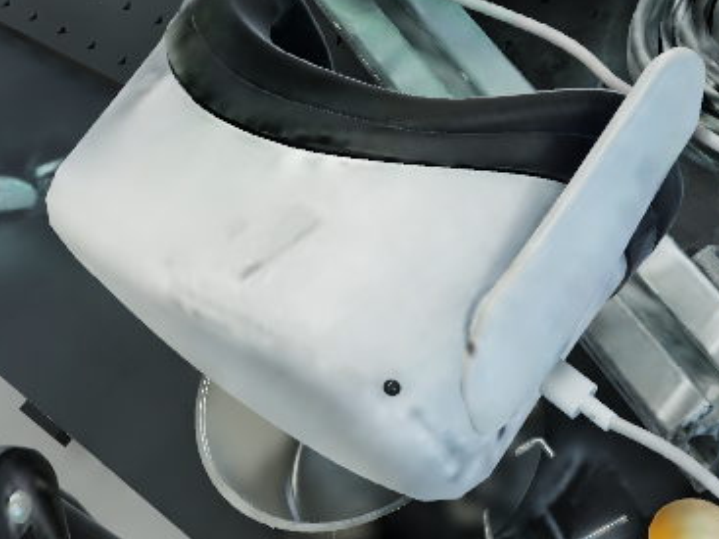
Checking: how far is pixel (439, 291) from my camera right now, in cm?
~38.5 cm.
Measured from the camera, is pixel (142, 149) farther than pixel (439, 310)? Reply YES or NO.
YES.
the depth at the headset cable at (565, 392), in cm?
~40.2 cm.
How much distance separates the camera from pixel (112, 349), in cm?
~62.0 cm.
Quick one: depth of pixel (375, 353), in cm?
~38.0 cm.
